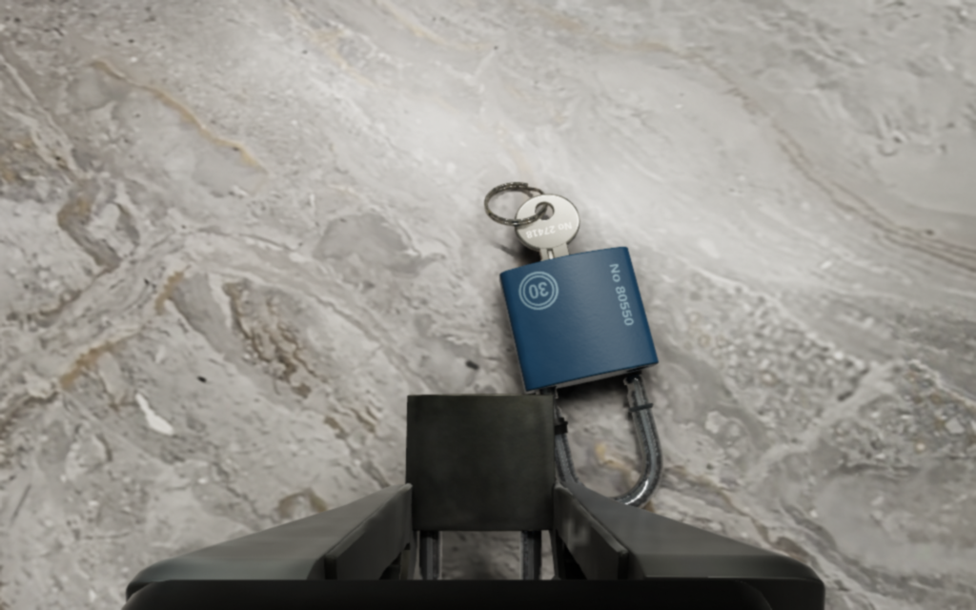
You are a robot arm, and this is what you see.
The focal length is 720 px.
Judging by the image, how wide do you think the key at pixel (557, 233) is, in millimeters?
17 mm.

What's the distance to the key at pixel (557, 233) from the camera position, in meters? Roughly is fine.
0.21 m.

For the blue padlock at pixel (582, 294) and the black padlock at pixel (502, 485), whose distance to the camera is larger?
The blue padlock.

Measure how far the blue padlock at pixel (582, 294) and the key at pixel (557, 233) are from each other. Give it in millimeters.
22 mm.

